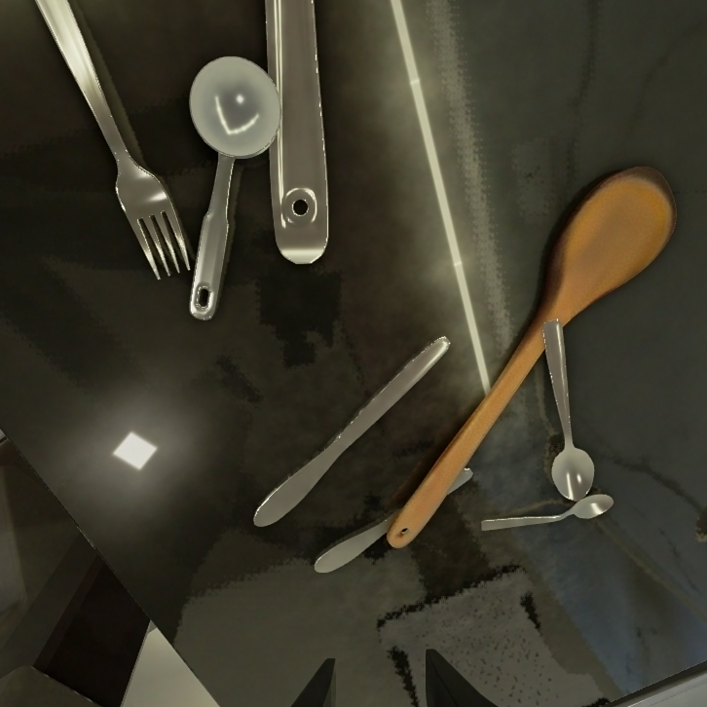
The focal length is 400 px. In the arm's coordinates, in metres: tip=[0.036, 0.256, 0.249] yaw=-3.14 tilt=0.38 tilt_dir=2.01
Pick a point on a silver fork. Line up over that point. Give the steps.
Silver fork: pixel (151, 200)
Where the gripper would land: (331, 418)
Gap right in the image ~ -0.091 m
Gap up in the image ~ 0.138 m
Image right, in the arm's axes = (cos(yaw), sin(yaw)) = (cos(-3.14), sin(-3.14)) = (-1.000, -0.002)
Image up, in the arm's axes = (-sin(yaw), cos(yaw)) = (0.002, -1.000)
Move = gap right * image right + gap up * image up = -0.091 * (-1.000, -0.002) + 0.138 * (0.002, -1.000) = (0.091, -0.138) m
Target = tip + move = (0.036, 0.256) + (0.091, -0.138) = (0.127, 0.118) m
Length of the move = sqrt(0.091**2 + (-0.138)**2) = 0.165 m
Lined up before moving (within 0.02 m)? 0.165 >= 0.02, so no
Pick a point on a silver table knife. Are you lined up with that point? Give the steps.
Silver table knife: pixel (313, 471)
Where the gripper would land: (331, 418)
Gap right in the image ~ -0.014 m
Gap up in the image ~ -0.039 m
Image right, in the arm's axes = (cos(yaw), sin(yaw)) = (cos(-3.14), sin(-3.14)) = (-1.000, -0.002)
Image up, in the arm's axes = (-sin(yaw), cos(yaw)) = (0.002, -1.000)
Move = gap right * image right + gap up * image up = -0.014 * (-1.000, -0.002) + (-0.039) * (0.002, -1.000) = (0.014, 0.039) m
Target = tip + move = (0.036, 0.256) + (0.014, 0.039) = (0.050, 0.295) m
Length of the move = sqrt(0.014**2 + 0.039**2) = 0.041 m
Lined up (within 0.02 m)? 0.041 >= 0.02, so no
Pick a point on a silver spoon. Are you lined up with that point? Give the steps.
Silver spoon: pixel (576, 478)
Where the gripper would land: (331, 418)
Gap right in the image ~ 0.195 m
Gap up in the image ~ -0.069 m
Image right, in the arm's axes = (cos(yaw), sin(yaw)) = (cos(-3.14), sin(-3.14)) = (-1.000, -0.002)
Image up, in the arm's axes = (-sin(yaw), cos(yaw)) = (0.002, -1.000)
Move = gap right * image right + gap up * image up = 0.195 * (-1.000, -0.002) + (-0.069) * (0.002, -1.000) = (-0.195, 0.069) m
Target = tip + move = (0.036, 0.256) + (-0.195, 0.069) = (-0.159, 0.325) m
Length of the move = sqrt((-0.195)**2 + 0.069**2) = 0.207 m
Lined up (within 0.02 m)? 0.207 >= 0.02, so no
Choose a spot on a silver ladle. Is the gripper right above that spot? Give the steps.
Silver ladle: pixel (295, 239)
Where the gripper would land: (331, 418)
Gap right in the image ~ -0.018 m
Gap up in the image ~ 0.118 m
Image right, in the arm's axes = (cos(yaw), sin(yaw)) = (cos(-3.14), sin(-3.14)) = (-1.000, -0.002)
Image up, in the arm's axes = (-sin(yaw), cos(yaw)) = (0.002, -1.000)
Move = gap right * image right + gap up * image up = -0.018 * (-1.000, -0.002) + 0.118 * (0.002, -1.000) = (0.018, -0.118) m
Target = tip + move = (0.036, 0.256) + (0.018, -0.118) = (0.054, 0.138) m
Length of the move = sqrt(0.018**2 + (-0.118)**2) = 0.119 m
Lined up (within 0.02 m)? 0.119 >= 0.02, so no
